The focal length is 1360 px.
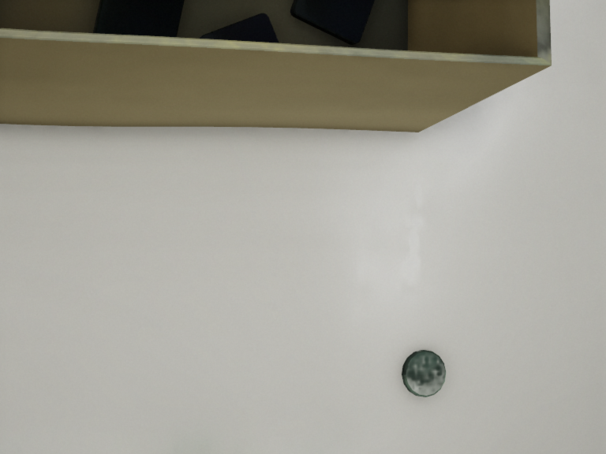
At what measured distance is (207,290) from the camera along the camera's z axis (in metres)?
0.39

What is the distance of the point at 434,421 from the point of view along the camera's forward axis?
1.349 ft

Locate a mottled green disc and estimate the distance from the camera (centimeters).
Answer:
[423, 381], 40.8 centimeters

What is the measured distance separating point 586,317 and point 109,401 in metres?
0.16

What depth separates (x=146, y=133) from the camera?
384 mm

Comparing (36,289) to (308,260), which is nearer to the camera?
(36,289)

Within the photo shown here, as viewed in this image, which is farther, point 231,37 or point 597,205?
point 597,205

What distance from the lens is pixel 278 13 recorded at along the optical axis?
15.68 inches

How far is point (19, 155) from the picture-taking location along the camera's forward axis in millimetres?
371

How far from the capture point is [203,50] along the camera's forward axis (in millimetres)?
316

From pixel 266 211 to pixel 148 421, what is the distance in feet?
0.23

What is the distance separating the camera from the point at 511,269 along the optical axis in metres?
0.42

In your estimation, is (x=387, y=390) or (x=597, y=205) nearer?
(x=387, y=390)

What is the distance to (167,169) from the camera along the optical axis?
386 millimetres

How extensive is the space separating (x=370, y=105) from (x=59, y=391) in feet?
0.38

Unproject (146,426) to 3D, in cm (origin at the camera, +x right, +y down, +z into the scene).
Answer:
(-4.4, 5.6, 37.9)

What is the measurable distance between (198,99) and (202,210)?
0.04 metres

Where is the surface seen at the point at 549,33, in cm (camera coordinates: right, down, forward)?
(6.3, -5.0, 34.8)
